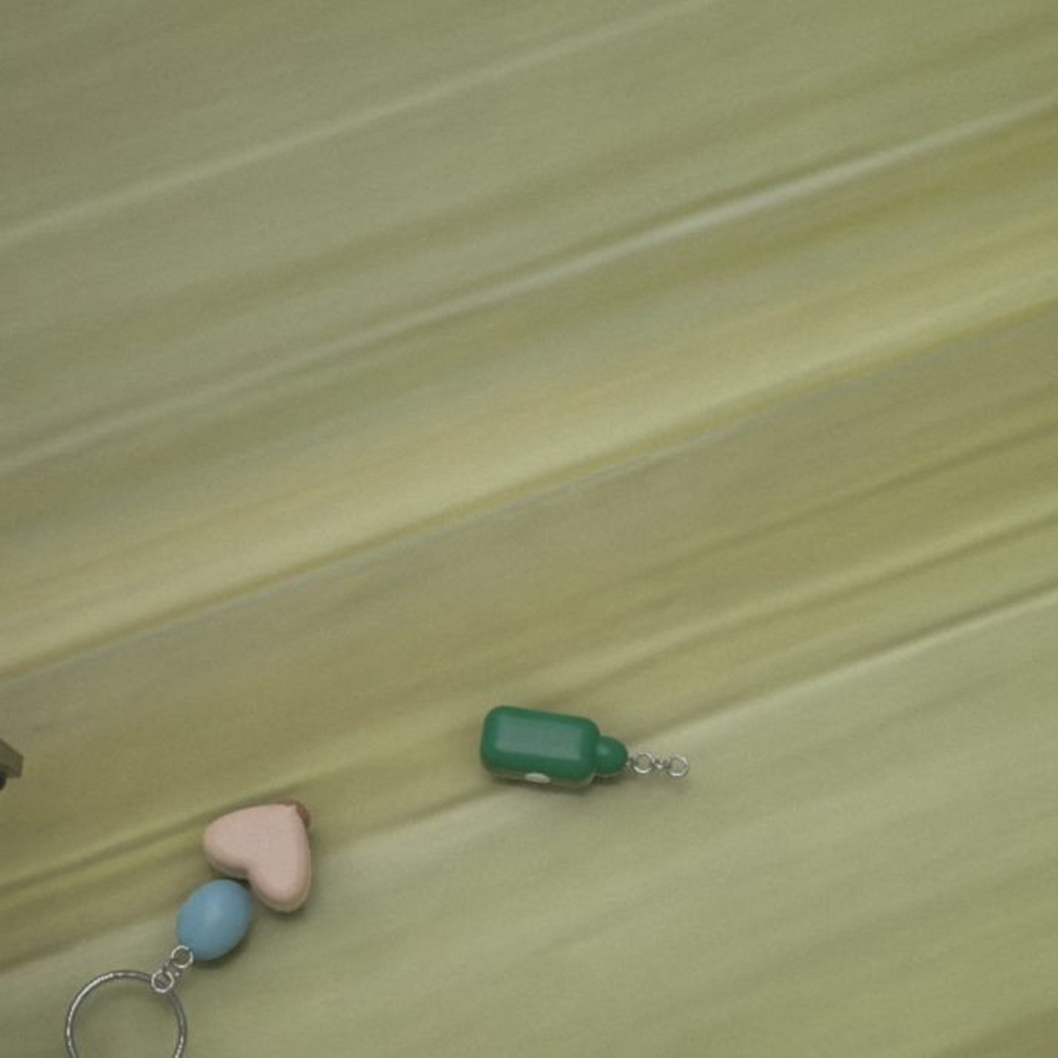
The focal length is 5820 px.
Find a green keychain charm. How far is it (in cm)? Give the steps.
Position in the image: (545, 754)
Edges: (579, 785), (590, 718)
Apparent span = √((590 − 579)² + (785 − 718)²) = 68 px
Real span ≈ 1.3 cm
Depth = focal length × real span ÷ apparent span = 5820 × 1.3 ÷ 68 = 111.3 cm
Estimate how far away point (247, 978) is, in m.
1.11
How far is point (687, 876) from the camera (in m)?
1.12
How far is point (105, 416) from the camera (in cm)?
114.8
